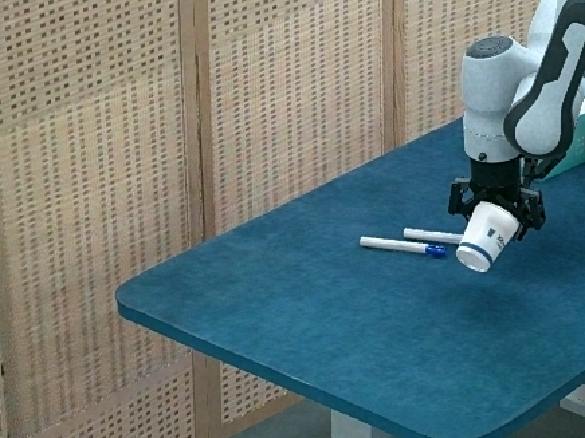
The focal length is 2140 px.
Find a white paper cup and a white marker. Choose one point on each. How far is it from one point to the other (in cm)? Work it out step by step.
White paper cup: pixel (478, 243), depth ≈ 319.4 cm
White marker: pixel (385, 243), depth ≈ 339.7 cm
Offset across the image ≈ 14.2 cm
Depth offset = 339.7 − 319.4 = 20.3 cm
Distance = √(offset across the image² + depth offset²) = √(14.2² + 20.3²) = 24.8 cm
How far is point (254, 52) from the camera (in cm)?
391.7
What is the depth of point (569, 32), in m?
2.95
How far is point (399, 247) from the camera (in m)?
3.39
